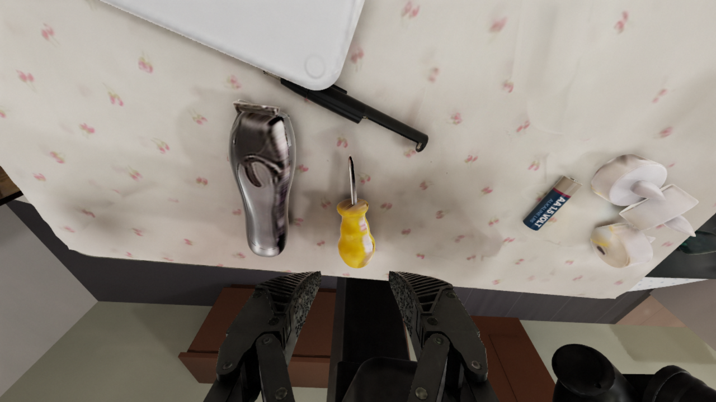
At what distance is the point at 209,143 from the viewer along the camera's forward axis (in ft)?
0.586

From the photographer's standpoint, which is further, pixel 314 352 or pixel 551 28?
pixel 314 352

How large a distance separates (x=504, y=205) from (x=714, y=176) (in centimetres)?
16.3

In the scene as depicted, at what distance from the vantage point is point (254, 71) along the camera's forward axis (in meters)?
0.152

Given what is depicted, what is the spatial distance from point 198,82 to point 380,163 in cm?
13.6

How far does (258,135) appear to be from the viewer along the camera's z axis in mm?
144

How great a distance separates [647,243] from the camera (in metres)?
0.191

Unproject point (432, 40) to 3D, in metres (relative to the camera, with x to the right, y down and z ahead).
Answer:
(0.045, -0.097, 0.143)

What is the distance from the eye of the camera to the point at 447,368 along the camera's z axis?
0.103 metres

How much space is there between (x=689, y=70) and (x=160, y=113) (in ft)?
1.155

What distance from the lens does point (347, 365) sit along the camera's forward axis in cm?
41.8

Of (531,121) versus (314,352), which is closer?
(531,121)

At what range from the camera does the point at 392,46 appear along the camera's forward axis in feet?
0.475

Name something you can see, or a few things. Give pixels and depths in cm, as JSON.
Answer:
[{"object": "tipped white tea light", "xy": [635, 248], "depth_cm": 19.2}, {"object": "grey hair clipper", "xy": [257, 148], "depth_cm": 14.6}, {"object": "yellow screwdriver", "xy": [352, 224], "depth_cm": 19.1}]

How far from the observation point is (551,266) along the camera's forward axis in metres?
0.250

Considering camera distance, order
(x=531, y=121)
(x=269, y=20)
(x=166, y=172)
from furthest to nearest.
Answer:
(x=166, y=172) → (x=531, y=121) → (x=269, y=20)

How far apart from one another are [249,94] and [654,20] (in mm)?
249

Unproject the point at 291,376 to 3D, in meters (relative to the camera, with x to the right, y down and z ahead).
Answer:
(-0.464, 1.229, 1.656)
